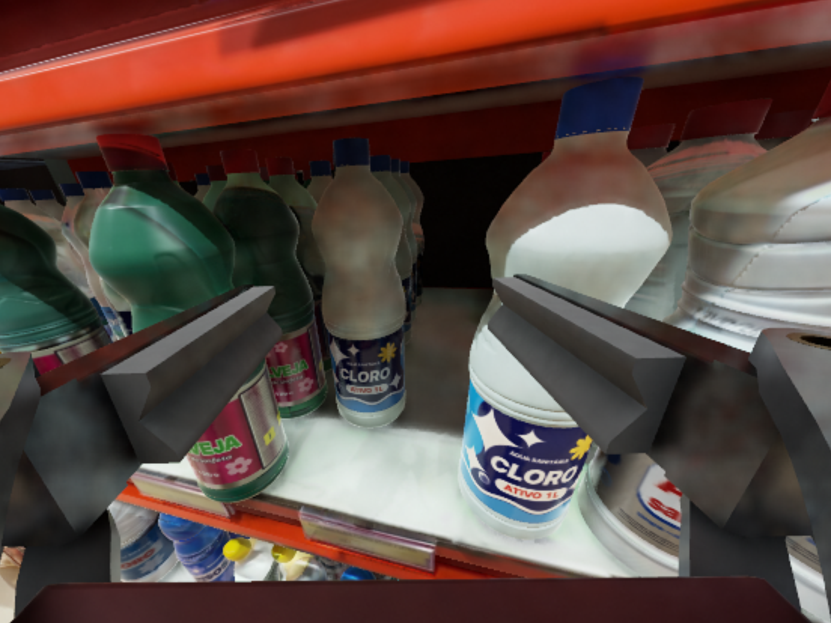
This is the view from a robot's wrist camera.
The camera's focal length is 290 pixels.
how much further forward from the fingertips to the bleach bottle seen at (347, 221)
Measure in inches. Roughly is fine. 4
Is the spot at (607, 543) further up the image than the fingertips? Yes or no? no
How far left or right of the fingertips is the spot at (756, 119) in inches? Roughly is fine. right by 8
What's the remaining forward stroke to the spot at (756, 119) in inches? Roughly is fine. 3
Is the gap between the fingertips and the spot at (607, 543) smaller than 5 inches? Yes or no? no
